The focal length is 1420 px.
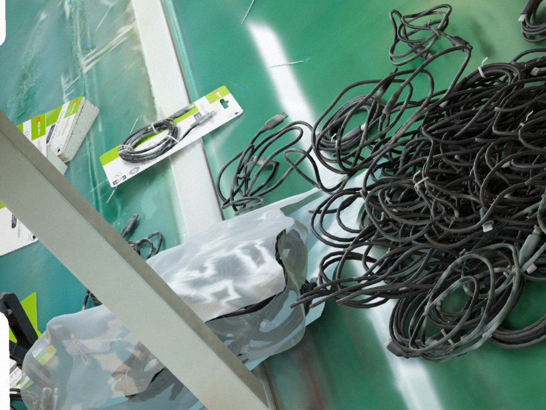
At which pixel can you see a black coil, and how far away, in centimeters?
(383,89), 130.8 centimeters

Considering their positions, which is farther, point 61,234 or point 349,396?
point 349,396

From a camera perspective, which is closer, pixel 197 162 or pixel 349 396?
pixel 349 396

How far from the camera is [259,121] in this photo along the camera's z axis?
164.3 centimetres

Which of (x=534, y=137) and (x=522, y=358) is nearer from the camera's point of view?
(x=522, y=358)

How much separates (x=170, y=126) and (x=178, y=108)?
0.275 feet

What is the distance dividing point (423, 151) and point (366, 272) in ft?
0.488

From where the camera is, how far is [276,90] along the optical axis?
167.2cm

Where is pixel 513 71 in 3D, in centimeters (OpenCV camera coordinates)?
(21.9, -12.2, 129.4)

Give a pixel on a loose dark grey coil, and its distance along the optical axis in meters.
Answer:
(261, 163), 1.544 meters

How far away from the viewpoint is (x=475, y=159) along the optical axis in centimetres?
120.3

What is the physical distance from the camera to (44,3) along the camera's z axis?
8.044ft

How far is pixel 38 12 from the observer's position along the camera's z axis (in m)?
2.437

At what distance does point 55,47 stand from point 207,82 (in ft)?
1.713

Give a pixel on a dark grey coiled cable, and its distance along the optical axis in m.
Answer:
(415,47), 1.457 m

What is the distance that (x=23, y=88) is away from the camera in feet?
7.258

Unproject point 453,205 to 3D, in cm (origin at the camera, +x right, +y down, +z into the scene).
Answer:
(14.9, 0.0, 116.6)

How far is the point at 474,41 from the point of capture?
1464mm

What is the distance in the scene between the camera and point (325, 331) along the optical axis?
4.176 feet

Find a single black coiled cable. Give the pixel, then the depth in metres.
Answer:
(529, 31), 1.387 metres

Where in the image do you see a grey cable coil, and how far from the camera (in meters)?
[524,254], 1.095 meters

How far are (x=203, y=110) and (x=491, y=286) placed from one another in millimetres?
721

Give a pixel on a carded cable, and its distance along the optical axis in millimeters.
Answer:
(162, 140), 1690 millimeters
